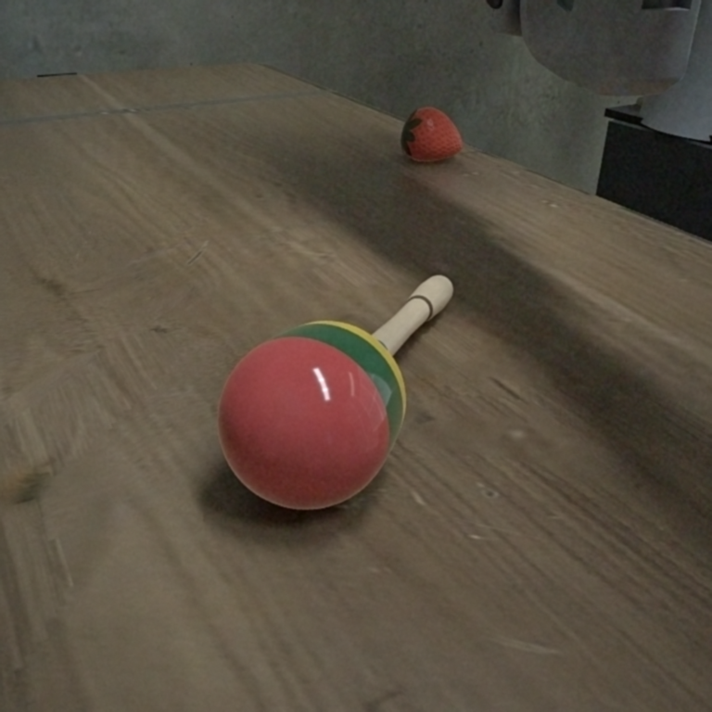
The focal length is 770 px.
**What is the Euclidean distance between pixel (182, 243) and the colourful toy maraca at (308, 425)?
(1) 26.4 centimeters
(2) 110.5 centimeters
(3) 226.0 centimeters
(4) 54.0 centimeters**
1

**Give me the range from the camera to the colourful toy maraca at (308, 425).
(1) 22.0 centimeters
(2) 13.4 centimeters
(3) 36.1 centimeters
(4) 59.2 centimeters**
1

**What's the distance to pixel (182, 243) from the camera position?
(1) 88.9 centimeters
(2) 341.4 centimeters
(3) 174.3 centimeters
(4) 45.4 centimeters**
4

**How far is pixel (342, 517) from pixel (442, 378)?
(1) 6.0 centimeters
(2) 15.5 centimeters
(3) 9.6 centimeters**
3

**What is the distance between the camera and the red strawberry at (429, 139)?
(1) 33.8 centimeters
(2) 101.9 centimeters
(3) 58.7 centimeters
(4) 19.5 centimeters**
3

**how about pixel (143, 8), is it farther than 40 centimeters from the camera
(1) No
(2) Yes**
2

